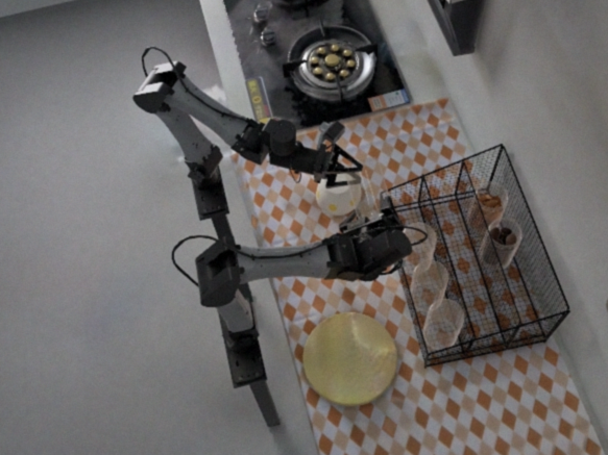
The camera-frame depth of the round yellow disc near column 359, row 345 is 1.72 meters.
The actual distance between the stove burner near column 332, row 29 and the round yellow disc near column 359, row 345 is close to 0.96 meters.
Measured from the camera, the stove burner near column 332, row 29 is 2.15 meters away.
